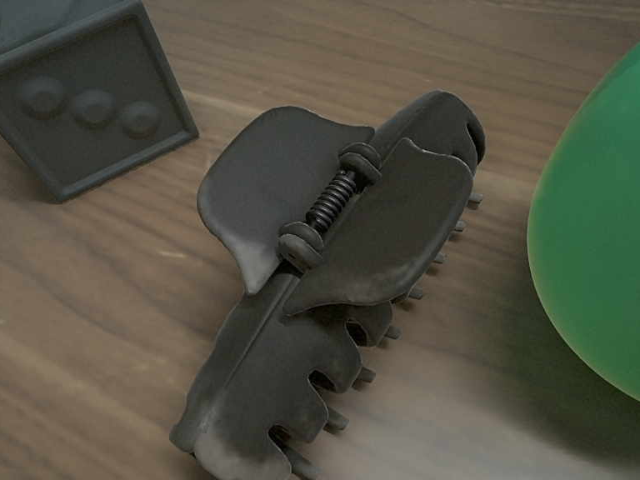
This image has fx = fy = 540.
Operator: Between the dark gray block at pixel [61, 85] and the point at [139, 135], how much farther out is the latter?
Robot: 0.9 inches
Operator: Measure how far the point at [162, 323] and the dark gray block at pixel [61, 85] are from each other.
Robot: 2.9 inches
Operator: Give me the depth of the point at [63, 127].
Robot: 6.4 inches
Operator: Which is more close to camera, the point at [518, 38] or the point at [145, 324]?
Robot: the point at [145, 324]
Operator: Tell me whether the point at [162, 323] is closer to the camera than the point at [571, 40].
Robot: yes
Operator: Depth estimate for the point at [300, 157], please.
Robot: 4.4 inches
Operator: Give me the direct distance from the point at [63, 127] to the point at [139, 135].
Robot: 0.9 inches
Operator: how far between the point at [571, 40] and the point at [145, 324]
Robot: 6.6 inches
